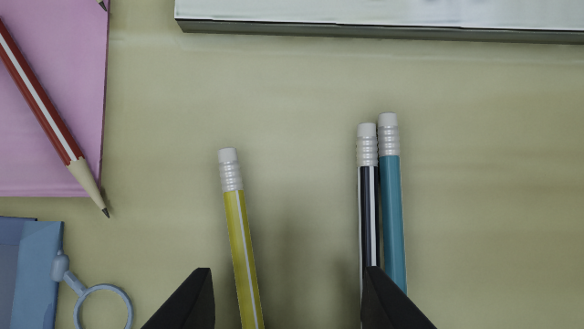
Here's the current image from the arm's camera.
Homework: given the wrist camera view, must the robot's hand move up or down to point directly at the surface at <567, 311>?
=> down
Where does the teal pencil at <394, 266> sit, left or right, with respect to the gripper?
=> right
How much left-right adjustment before the fingers are lined up with the yellow pencil at <234, 177>? Round it.
=> left 2 centimetres
How far forward is the black pencil at <371, 249>, measured from the fingertips along where the gripper points? Round it.
=> 5 centimetres
Which way and how far, horizontally and vertically, to line the fingers up with the surface at <71, 115>? Round it.
=> left 8 centimetres and up 0 centimetres
